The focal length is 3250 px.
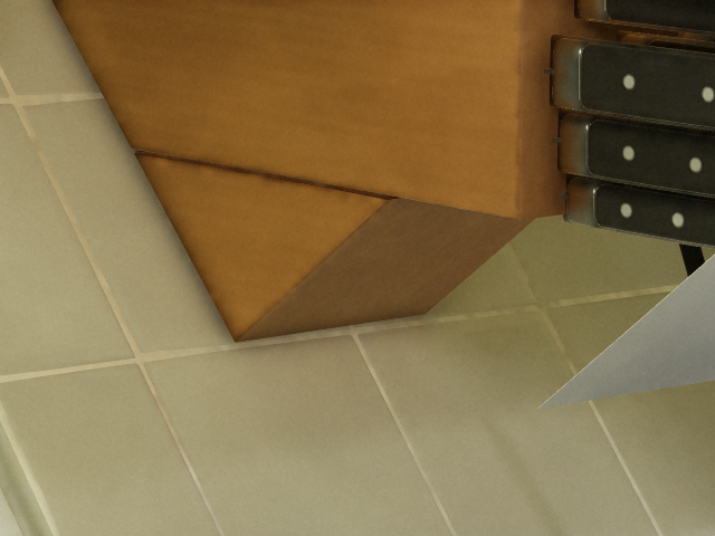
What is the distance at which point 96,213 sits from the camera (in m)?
1.185

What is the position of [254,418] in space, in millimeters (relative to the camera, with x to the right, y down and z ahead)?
(-37, 54, 1176)

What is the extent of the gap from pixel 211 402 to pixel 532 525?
0.147 m

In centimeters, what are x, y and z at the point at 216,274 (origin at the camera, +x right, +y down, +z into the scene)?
(-5.2, 0.2, 119.1)

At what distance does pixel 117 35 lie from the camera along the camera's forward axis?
1.208 metres

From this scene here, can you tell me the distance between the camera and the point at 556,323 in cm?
131.6

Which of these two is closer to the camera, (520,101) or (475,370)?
(520,101)

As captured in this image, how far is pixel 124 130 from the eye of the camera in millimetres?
1213

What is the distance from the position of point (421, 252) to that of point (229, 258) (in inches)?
2.81

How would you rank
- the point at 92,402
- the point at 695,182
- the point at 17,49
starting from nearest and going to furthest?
the point at 695,182 < the point at 92,402 < the point at 17,49

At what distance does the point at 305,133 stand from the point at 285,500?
0.132 meters

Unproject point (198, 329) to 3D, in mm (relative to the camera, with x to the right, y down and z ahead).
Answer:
(-58, 23, 1184)

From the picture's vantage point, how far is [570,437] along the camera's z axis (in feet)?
4.204

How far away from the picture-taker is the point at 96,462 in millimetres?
1116

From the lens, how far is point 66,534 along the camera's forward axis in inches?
42.92

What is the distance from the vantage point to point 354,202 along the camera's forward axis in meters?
1.138

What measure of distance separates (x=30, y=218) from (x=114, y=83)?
77 millimetres

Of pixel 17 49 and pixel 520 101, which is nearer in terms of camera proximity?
pixel 520 101

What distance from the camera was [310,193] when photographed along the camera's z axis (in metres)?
1.152

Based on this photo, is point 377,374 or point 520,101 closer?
point 520,101

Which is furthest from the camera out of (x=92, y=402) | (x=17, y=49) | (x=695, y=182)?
(x=17, y=49)

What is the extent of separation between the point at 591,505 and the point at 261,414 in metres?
0.158

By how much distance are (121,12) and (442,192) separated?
0.167 metres
